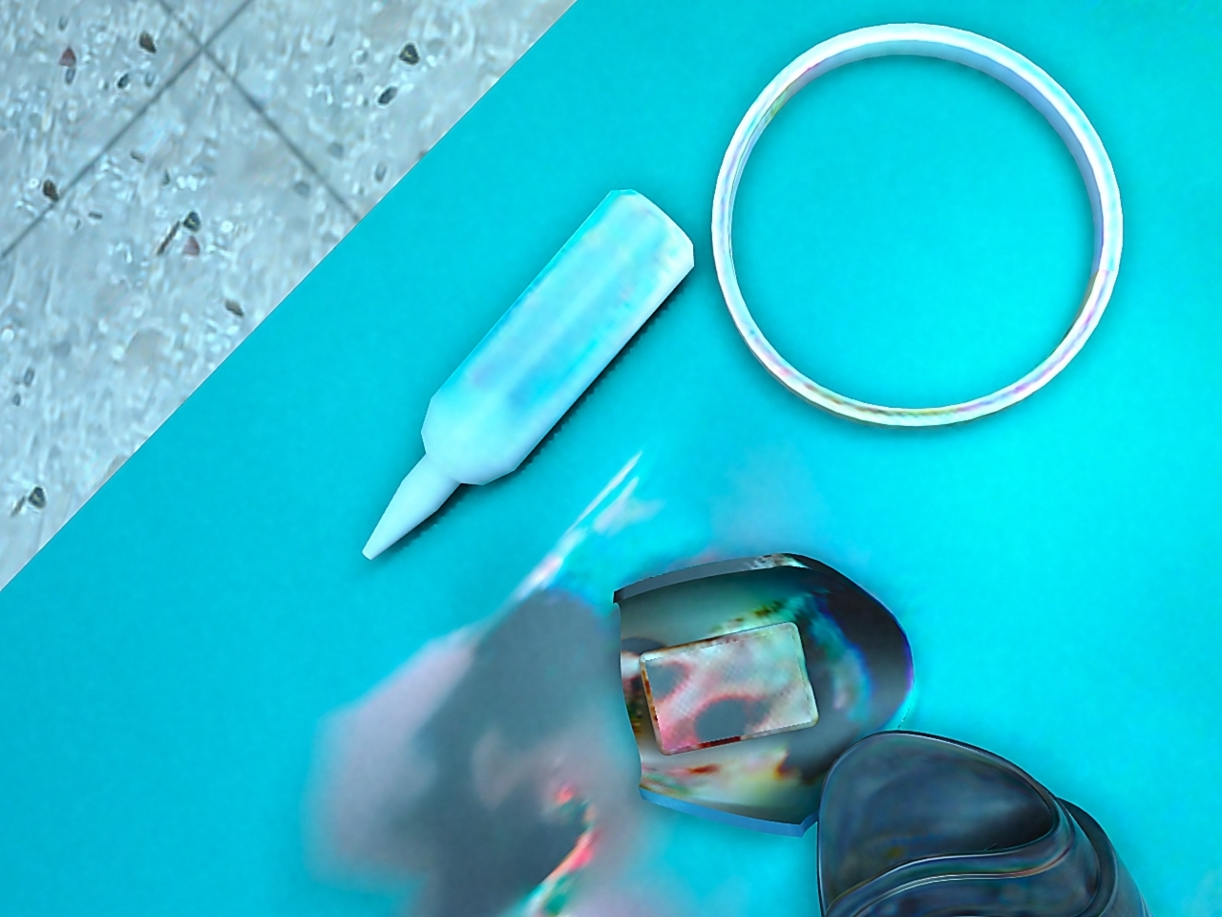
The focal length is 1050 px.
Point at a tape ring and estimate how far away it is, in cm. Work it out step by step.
Pixel: (1065, 121)
Edges: (711, 226), (1122, 226)
Size in the image = 1122 - 711 = 411 px
Real size: about 8.3 cm
Depth = focal length * real size / size in the image = 1050 * 8.3 / 411 = 21.2 cm
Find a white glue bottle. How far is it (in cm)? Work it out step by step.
Pixel: (515, 357)
Edges: (366, 557), (665, 214)
Size in the image = sqrt((665 - 366)^2 + (557 - 214)^2) = 455 px
Real size: about 9.8 cm
Depth = focal length * real size / size in the image = 1050 * 9.8 / 455 = 22.6 cm
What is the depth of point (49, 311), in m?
1.112
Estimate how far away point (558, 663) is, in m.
0.235
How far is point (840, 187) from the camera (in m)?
0.231
